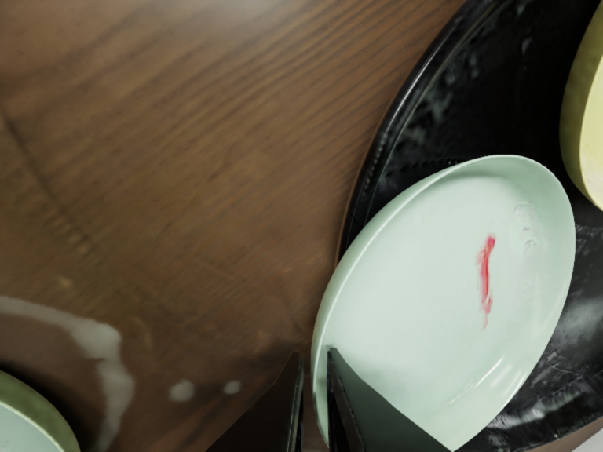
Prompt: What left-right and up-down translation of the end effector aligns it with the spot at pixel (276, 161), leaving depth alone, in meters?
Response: 0.018 m to the left and 0.090 m up to line up with the spot at pixel (276, 161).

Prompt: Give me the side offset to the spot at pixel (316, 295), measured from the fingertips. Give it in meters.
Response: From here, 0.003 m to the right.

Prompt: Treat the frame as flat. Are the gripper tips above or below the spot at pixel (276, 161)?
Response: In the frame, the gripper tips are below the spot at pixel (276, 161).

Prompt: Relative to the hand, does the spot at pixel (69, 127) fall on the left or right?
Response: Left, no doubt.

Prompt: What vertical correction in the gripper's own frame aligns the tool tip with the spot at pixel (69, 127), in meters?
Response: The TCP, moving up or down in the tool frame to center on the spot at pixel (69, 127), needs to go 0.103 m up.

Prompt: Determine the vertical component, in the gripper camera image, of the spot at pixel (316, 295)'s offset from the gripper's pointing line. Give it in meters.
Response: Go 0.013 m up.

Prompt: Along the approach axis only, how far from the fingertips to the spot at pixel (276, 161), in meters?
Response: Roughly 0.029 m ahead of the tips.

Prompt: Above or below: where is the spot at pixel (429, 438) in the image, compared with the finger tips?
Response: In the image, the spot at pixel (429, 438) is below the finger tips.

